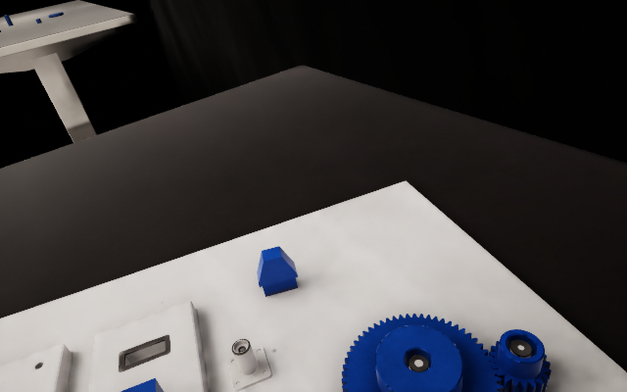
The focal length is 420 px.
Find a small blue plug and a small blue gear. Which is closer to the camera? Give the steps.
Small blue plug: pixel (270, 277), depth: about 22.1 cm
Small blue gear: pixel (527, 371), depth: about 15.6 cm
Depths: 15.6 < 22.1
Closer: small blue gear
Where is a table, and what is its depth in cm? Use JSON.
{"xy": [29, 47], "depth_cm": 119.2}
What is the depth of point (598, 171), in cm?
28.7
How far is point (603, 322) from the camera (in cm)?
19.2
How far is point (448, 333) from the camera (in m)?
0.181
